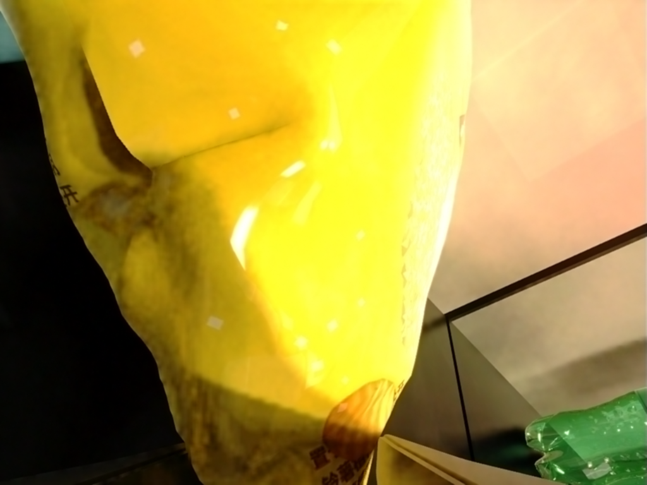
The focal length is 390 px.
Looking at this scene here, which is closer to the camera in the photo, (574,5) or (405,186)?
(405,186)

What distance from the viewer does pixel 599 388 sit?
395mm

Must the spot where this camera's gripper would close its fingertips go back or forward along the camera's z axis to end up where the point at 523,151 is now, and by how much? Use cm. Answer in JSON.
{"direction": "forward", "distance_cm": 17.0}

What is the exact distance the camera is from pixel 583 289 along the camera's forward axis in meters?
0.32

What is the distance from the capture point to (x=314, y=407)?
0.06 m

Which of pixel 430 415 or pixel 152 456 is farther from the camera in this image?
pixel 430 415

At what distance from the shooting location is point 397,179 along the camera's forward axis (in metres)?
0.07

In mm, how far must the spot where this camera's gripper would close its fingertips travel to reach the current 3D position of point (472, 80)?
227

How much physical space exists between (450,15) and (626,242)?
30.3 cm

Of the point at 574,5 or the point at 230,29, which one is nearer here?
the point at 230,29

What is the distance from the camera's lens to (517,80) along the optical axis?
23.4cm

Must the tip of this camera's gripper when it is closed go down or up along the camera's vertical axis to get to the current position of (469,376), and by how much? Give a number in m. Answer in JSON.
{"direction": "down", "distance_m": 0.064}

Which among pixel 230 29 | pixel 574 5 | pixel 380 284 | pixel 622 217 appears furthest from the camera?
pixel 622 217

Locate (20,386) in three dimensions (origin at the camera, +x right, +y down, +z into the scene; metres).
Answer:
(-0.074, 0.035, 0.097)

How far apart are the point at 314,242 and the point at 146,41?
0.03 meters

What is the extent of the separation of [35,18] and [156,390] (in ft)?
0.34

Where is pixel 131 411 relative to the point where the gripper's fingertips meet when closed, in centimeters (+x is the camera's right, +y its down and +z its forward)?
(-5.0, 0.1, 2.5)

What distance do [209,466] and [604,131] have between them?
11.30 inches

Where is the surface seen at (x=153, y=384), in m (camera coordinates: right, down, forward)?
(-0.053, 0.044, 0.122)

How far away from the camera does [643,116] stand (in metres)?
0.24

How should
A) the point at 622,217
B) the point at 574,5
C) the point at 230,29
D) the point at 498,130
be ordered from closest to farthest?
the point at 230,29
the point at 574,5
the point at 498,130
the point at 622,217

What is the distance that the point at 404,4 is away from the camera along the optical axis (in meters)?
0.06

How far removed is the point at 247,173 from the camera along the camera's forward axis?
52 millimetres

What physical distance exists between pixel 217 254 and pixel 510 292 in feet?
1.11

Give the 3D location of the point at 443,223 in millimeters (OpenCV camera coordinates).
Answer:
(30, -5, 99)

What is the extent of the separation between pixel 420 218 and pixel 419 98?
2.2cm

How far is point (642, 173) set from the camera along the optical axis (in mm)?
259
